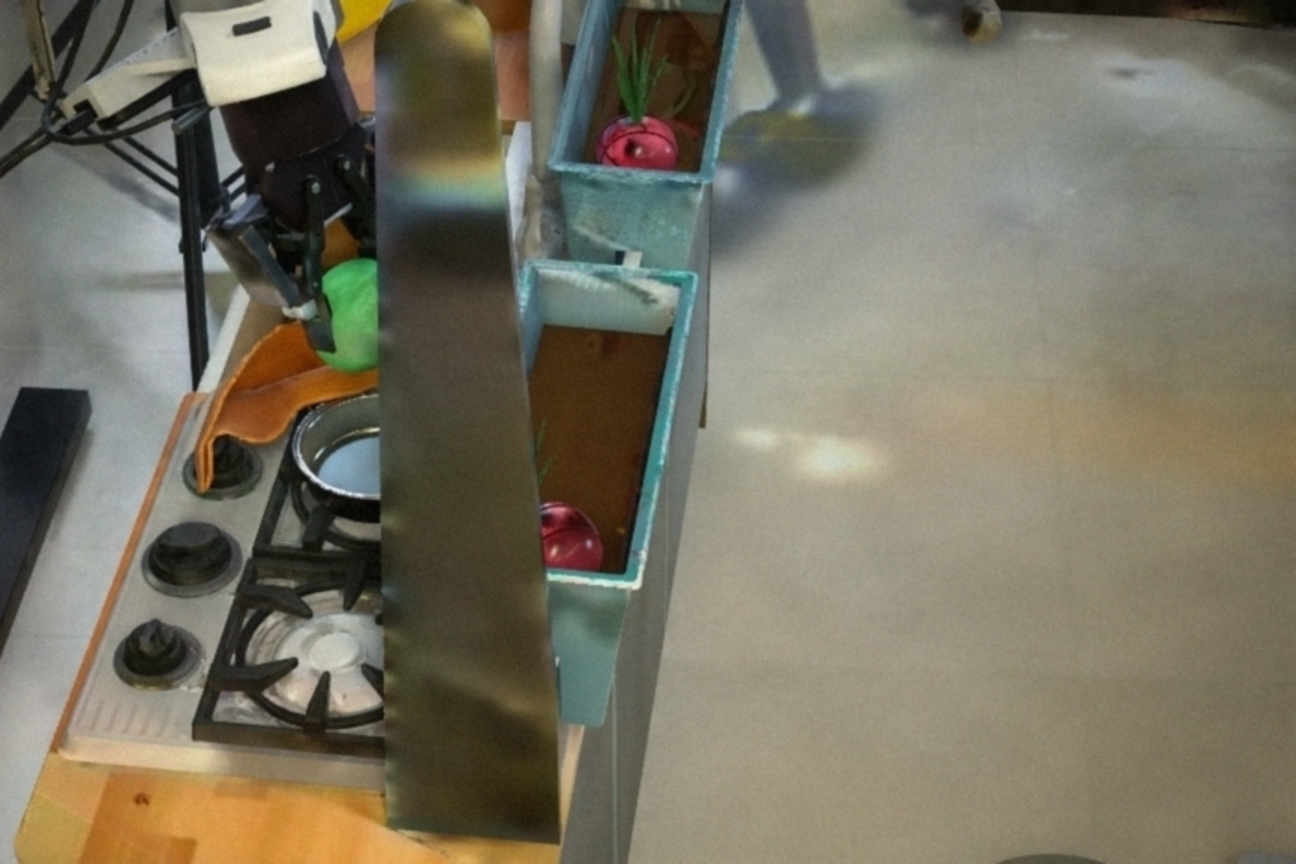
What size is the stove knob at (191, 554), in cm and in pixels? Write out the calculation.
Physical size ~ 4.9 cm
Edge pixels: (148, 554), (232, 554)
Size in pixels = 232 - 148 = 84 px
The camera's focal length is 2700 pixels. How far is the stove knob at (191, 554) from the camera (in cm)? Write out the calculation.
Distance from the camera = focal length * physical size / size in pixels = 2700 * 4.9 / 84 = 157.5 cm
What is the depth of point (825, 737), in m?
2.270
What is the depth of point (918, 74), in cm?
302.6
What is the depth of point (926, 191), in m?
2.857
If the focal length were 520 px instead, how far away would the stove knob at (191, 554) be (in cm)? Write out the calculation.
Distance from the camera = focal length * physical size / size in pixels = 520 * 4.9 / 84 = 30.3 cm
